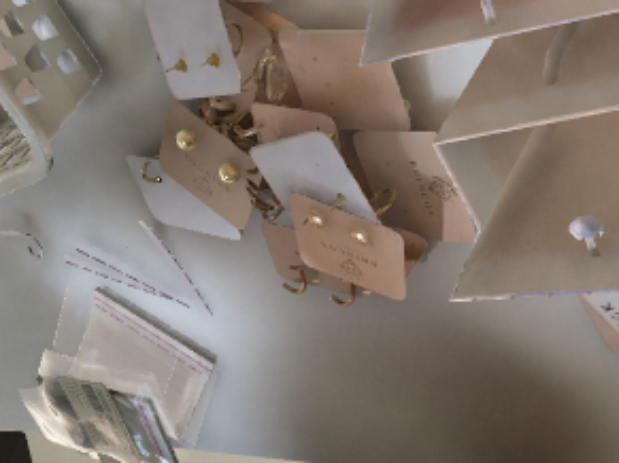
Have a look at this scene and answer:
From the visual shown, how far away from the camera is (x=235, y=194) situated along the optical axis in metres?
0.463

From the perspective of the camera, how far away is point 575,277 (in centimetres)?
22.1

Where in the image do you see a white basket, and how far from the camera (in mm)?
(49,41), 459 mm

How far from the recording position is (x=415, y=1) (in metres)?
0.220

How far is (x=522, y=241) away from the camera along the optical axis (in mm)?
243

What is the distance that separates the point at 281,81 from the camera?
43.1cm

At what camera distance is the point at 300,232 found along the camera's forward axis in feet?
1.405

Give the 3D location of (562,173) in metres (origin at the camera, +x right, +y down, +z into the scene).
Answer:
(0.062, -0.014, 0.259)

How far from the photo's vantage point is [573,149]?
0.266 meters

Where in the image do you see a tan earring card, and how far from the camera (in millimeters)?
(203, 162), 464 millimeters

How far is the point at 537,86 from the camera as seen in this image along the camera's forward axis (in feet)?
0.679
